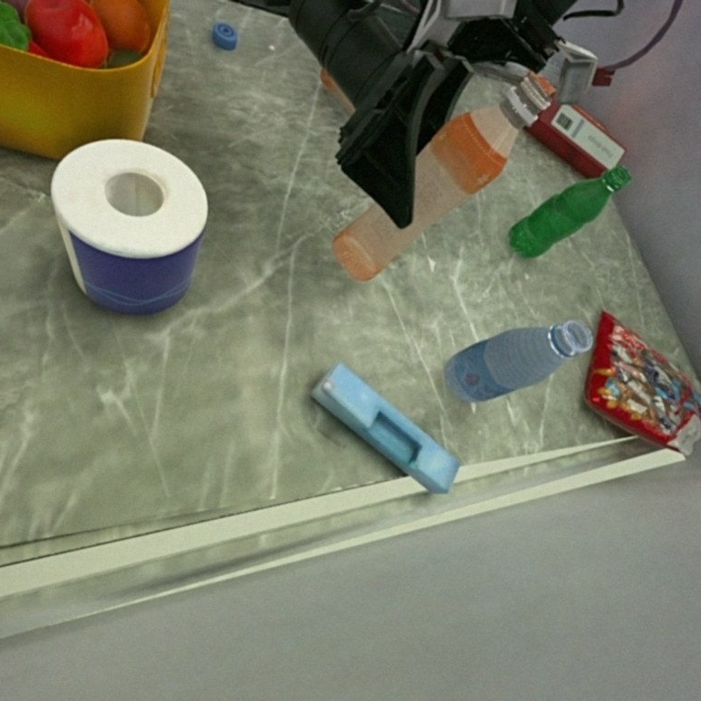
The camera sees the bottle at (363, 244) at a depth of 39.5 centimetres.
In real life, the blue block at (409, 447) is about 17.2 centimetres long.
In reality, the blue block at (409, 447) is 4.5 centimetres wide.
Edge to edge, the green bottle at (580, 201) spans 5.7 centimetres.
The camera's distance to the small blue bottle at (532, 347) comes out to 37.4 centimetres.
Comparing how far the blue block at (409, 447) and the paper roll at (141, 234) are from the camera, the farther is the blue block.
